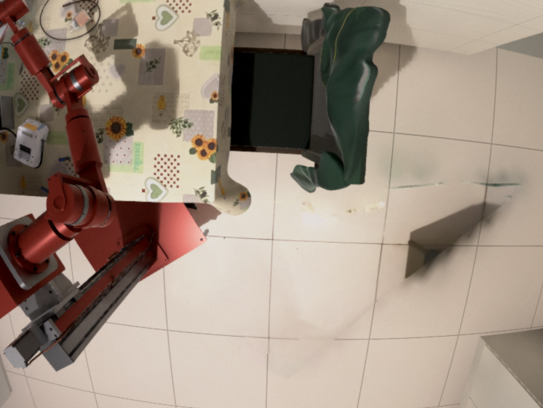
Input: Would you say the green jacket @ [351, 97] sits under 40 centimetres away from the camera? (yes/no)
Output: no
Input: From where this photo was taken, how far away is the white blood pressure monitor @ [30, 130], in centimeters?
Output: 100.2 centimetres
Input: So how far is the white blood pressure monitor @ [30, 130] from the green jacket @ [351, 97], in centimeters?
Output: 92.5 centimetres
Input: dist the point at [118, 246] to the point at [266, 138], in centimeters?
Output: 85.0 centimetres
Input: Along the viewing direction, how far away is the point at [266, 138], in centimeters?
Output: 137.1 centimetres
Input: Estimate depth: the point at [365, 156]. (Unit: centimeters)
Output: 90.7 centimetres
Input: From the point at [172, 207], how far is the point at [365, 156], in centimeters?
Output: 97.1 centimetres
